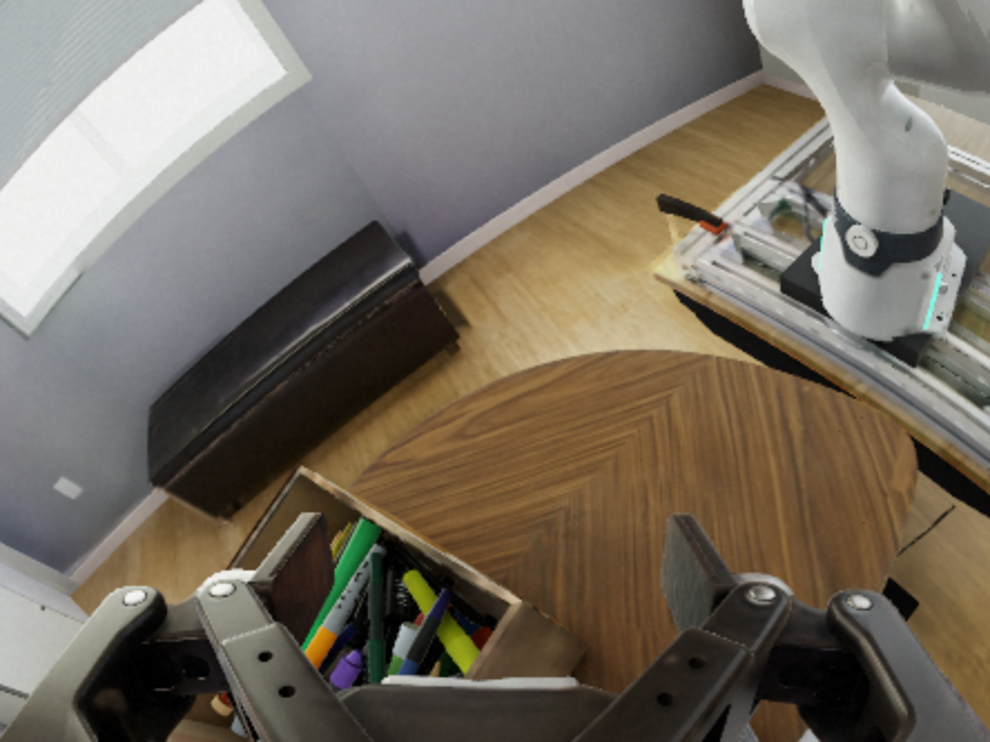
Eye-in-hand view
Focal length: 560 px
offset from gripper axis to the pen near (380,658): left by 8 centimetres and down by 15 centimetres
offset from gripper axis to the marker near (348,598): left by 10 centimetres and down by 13 centimetres
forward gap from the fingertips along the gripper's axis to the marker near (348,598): 15 centimetres
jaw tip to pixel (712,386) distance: 29 centimetres
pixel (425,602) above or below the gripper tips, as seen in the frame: below
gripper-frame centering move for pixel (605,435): right by 7 centimetres and down by 5 centimetres
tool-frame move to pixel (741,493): right by 15 centimetres, down by 7 centimetres and forward by 18 centimetres
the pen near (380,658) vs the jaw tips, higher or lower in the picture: lower
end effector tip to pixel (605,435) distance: 26 centimetres
